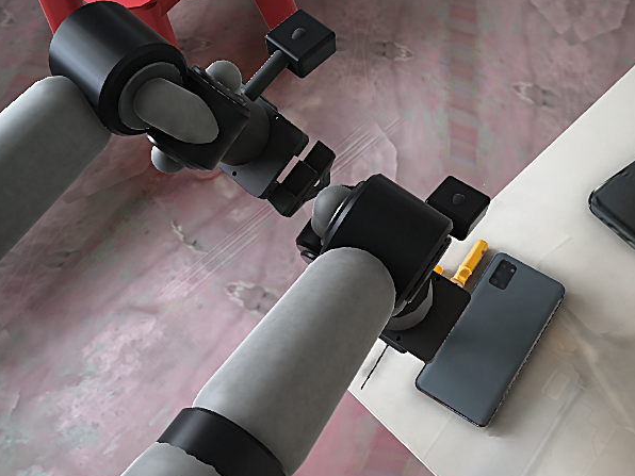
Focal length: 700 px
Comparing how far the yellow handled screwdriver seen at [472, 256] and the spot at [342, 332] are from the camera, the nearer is the spot at [342, 332].
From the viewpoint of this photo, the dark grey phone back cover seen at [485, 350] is 24.9 inches away.
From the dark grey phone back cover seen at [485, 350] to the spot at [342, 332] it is 12.7 inches.
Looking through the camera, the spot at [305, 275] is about 14.8 inches away.
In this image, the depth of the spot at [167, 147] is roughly 17.9 inches.
